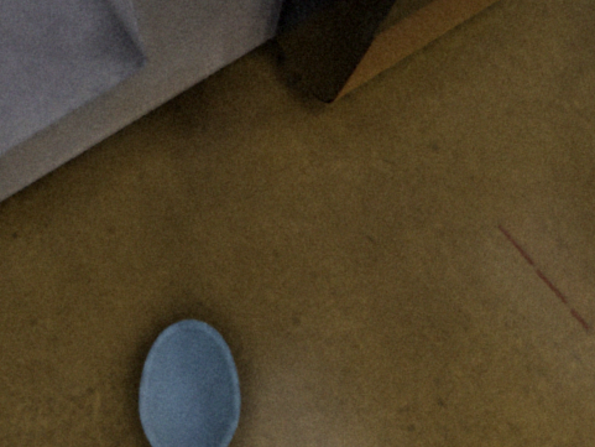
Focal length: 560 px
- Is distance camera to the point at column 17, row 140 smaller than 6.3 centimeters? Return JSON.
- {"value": false}
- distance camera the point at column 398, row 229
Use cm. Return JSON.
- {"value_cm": 21.0}
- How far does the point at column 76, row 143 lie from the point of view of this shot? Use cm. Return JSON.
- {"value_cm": 16.5}
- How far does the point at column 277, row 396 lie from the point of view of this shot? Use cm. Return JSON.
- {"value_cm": 19.3}
